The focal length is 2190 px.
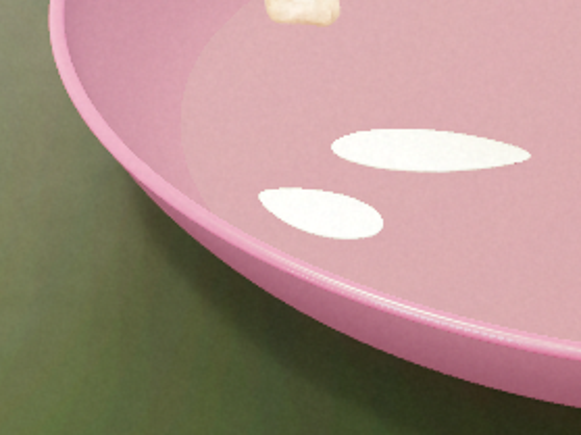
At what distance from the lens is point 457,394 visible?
276 mm

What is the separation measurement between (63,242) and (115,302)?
0.055ft

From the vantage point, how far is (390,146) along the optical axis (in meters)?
0.316

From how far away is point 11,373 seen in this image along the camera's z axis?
0.279 meters

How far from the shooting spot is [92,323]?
28.8 cm

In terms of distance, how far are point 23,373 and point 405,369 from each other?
49 mm

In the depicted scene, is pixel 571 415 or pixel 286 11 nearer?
pixel 571 415

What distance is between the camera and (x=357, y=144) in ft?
1.039

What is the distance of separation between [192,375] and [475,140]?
64mm

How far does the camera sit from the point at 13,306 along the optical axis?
291mm

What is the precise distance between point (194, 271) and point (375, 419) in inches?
1.57

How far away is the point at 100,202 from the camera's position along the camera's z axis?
0.313 metres

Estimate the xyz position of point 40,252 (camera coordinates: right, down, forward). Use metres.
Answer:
(-0.035, 0.005, 0.302)

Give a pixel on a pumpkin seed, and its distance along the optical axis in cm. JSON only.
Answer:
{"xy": [394, 155], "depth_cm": 31.4}

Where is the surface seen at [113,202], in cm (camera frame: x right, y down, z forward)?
(-2.5, -0.2, 31.3)

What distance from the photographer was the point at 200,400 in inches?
10.81

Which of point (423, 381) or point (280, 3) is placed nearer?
point (423, 381)
